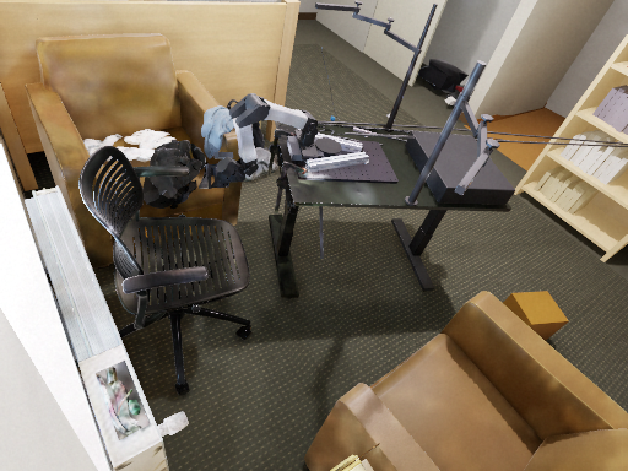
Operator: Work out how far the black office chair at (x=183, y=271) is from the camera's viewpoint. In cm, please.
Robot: 126
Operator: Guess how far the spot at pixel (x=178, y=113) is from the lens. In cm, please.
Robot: 221
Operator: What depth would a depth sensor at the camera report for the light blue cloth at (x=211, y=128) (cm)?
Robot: 187
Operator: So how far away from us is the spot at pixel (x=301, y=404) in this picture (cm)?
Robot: 176
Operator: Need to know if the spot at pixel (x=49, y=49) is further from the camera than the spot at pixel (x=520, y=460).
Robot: Yes.
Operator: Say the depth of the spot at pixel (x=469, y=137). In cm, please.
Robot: 205
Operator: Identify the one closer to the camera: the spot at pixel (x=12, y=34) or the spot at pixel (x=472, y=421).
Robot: spot at pixel (x=472, y=421)
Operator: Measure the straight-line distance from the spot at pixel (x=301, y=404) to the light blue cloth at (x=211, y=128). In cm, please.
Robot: 131
